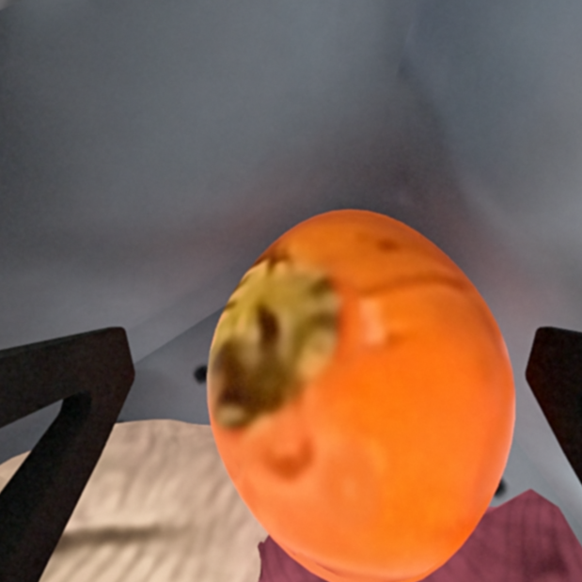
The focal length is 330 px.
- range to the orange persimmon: 7.1 centimetres.
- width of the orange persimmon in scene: 6.8 centimetres.
